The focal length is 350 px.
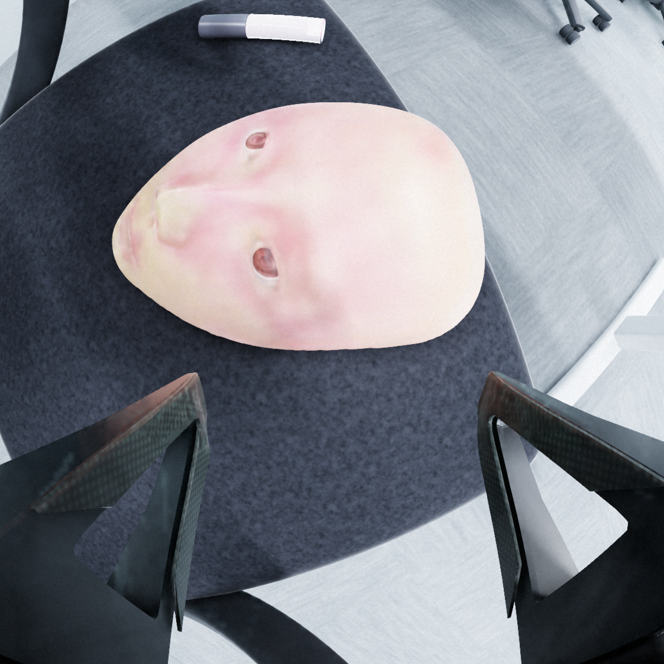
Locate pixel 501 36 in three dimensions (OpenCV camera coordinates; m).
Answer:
(0.506, -0.858, 0.695)

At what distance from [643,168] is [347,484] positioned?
1.272m

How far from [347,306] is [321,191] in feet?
0.163

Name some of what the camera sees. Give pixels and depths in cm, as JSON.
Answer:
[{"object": "lipstick", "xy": [214, 25], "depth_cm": 17.0}, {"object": "office chair", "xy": [572, 28], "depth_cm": 64.9}, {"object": "cosmetic tube", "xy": [286, 29], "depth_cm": 17.4}]

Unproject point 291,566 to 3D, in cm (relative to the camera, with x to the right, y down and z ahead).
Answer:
(-2.5, 15.4, 19.7)

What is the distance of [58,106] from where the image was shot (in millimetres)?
179

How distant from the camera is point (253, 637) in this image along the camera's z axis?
0.160 m

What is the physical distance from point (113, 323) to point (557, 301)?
845 mm

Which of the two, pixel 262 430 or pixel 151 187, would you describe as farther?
pixel 262 430

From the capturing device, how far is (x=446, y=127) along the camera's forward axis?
689mm

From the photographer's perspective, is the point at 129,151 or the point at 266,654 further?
the point at 129,151

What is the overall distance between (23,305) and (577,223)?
3.343 feet

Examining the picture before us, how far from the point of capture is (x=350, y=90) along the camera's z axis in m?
0.192

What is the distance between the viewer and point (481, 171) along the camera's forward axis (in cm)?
69.5

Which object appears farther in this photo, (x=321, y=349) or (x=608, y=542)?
(x=608, y=542)

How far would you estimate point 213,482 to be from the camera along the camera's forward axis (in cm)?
19.2

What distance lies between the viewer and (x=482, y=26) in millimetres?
692

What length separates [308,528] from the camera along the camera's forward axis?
19.6 cm
